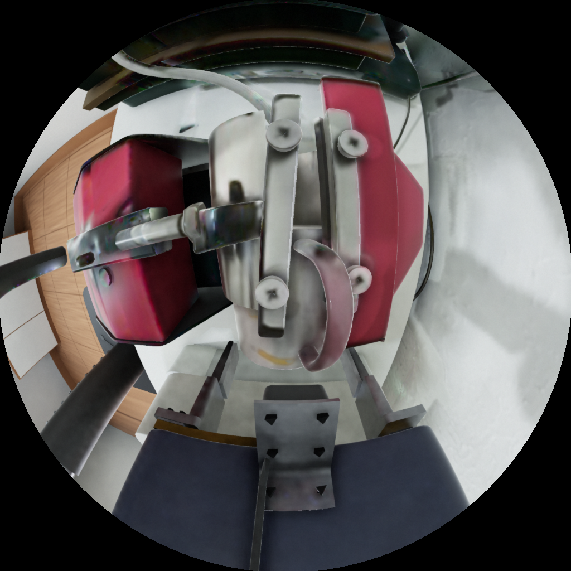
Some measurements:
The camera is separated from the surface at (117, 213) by 3.9 inches.
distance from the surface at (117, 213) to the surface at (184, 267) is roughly 3.6 inches
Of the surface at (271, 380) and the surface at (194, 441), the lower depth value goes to the surface at (194, 441).
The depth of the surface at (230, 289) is 4.7 inches.
